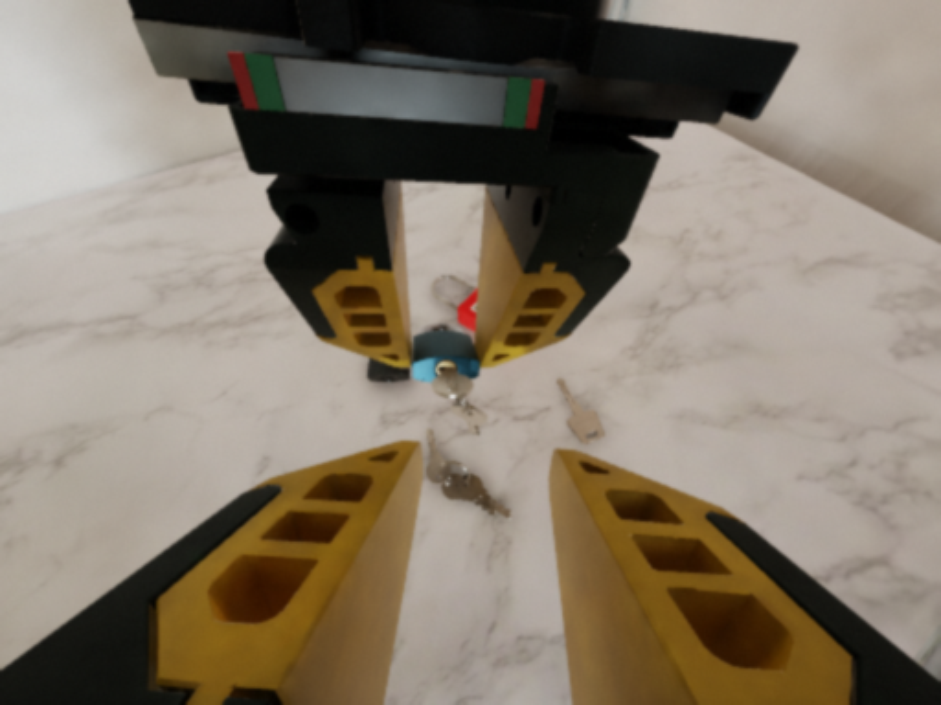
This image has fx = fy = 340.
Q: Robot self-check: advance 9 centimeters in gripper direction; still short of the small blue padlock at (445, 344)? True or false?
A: false
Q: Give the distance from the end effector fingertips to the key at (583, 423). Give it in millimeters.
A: That's about 167 millimeters.
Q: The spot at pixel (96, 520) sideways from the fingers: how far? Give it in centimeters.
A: Looks like 24.4 centimeters to the left.
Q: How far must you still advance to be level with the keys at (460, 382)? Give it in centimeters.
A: 2.3 centimeters along the approach axis.
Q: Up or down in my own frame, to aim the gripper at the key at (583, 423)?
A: In the tool frame, the vertical direction toward the key at (583, 423) is down.
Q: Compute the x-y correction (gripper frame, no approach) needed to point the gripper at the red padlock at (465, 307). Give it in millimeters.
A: The sideways and vertical offset from the gripper's axis to the red padlock at (465, 307) is 20 millimeters to the left and 29 millimeters down.
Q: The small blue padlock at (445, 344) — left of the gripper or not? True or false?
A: true
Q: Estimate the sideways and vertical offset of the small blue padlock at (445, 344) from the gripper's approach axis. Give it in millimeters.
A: It's 17 millimeters to the left and 12 millimeters up in the gripper's frame.
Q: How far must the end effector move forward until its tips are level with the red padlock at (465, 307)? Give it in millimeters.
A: Estimated 188 millimeters.
